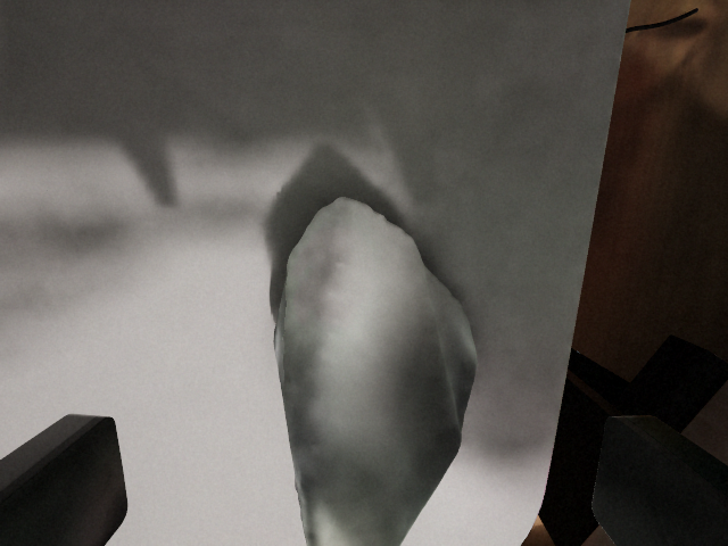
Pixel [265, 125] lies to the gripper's left.
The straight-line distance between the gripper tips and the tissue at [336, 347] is two centimetres.
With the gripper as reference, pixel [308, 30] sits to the left.
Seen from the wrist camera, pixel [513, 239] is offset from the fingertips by six centimetres to the right.
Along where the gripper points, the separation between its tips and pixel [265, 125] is seven centimetres.
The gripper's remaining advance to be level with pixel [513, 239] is seven centimetres.
